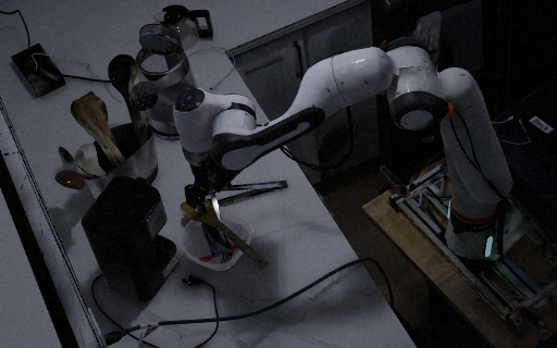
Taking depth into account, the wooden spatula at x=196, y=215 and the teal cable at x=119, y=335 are 0.5 m apart.
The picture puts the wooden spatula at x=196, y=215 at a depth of 2.7 m.
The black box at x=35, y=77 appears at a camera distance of 3.1 m.
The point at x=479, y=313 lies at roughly 2.7 m from the camera.
